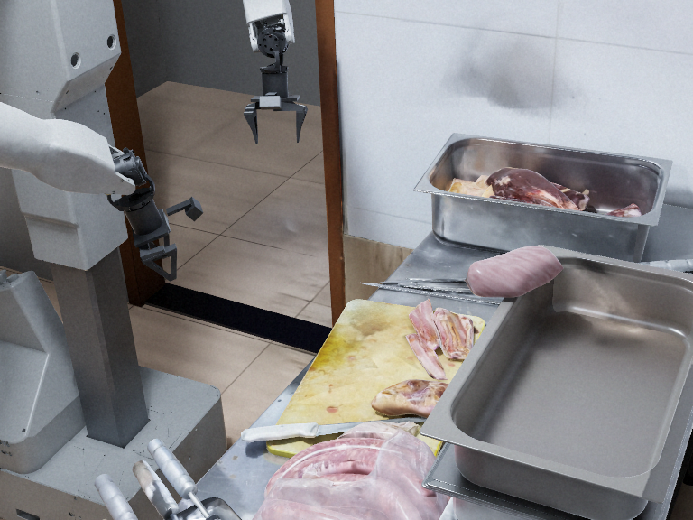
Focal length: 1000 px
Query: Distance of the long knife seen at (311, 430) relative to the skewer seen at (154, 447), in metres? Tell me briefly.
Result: Just about 0.28 m.
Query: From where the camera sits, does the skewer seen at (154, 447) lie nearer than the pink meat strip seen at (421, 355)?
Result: yes
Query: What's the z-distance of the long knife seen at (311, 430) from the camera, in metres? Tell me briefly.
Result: About 1.72 m from the camera.
